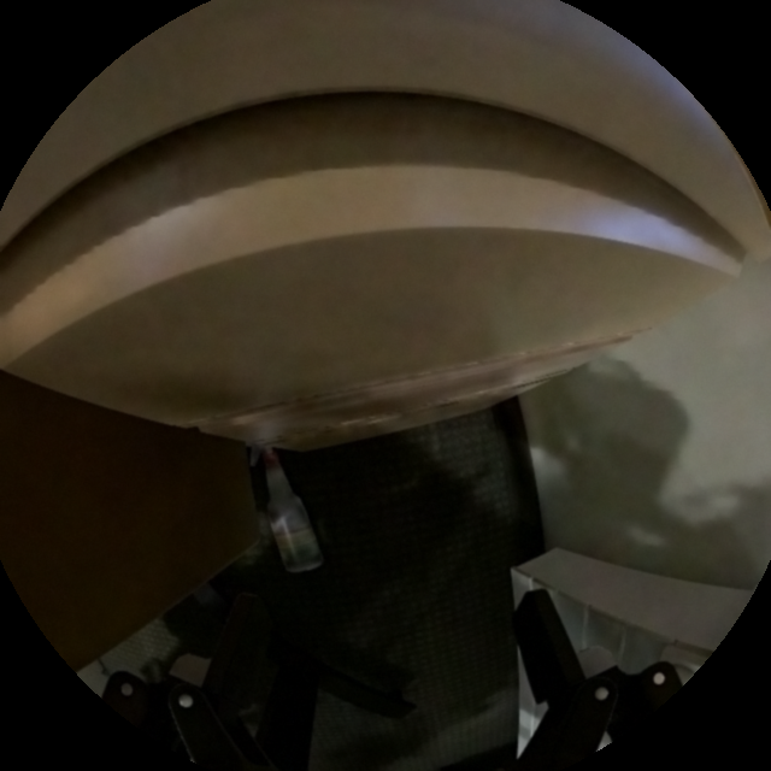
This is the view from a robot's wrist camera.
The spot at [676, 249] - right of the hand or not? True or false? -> True
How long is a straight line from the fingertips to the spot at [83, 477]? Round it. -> Around 0.22 meters
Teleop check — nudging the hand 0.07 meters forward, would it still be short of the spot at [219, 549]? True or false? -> True
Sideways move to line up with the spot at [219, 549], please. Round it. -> Left 0.22 meters
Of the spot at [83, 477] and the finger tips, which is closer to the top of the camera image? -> The spot at [83, 477]
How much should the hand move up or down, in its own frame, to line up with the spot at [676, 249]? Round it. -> Up 0.13 meters
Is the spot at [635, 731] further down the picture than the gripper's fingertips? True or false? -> True
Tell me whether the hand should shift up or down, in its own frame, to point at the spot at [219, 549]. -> Down
